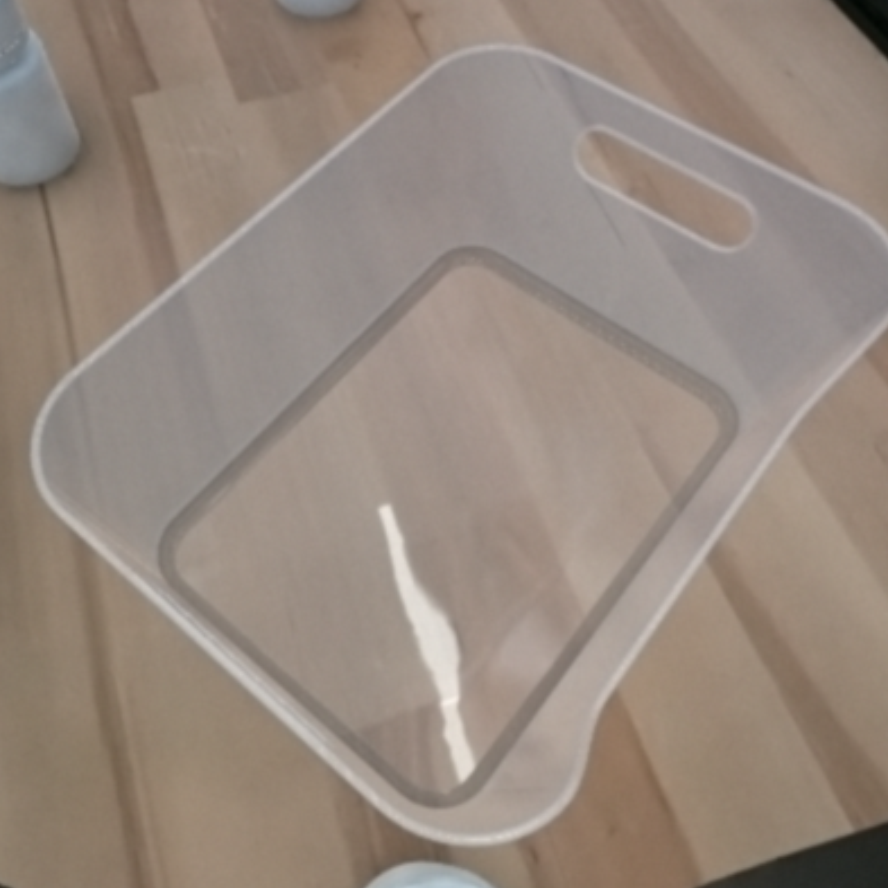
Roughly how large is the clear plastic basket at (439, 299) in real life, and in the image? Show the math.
Actual size ≈ 20.1 cm
Edge pixels: (248, 689), (645, 99)
Apparent size = √((645 - 248)² + (689 - 99)²) = 711 px
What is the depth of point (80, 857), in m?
0.21
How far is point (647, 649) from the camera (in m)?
0.24
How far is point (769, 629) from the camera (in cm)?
23.9
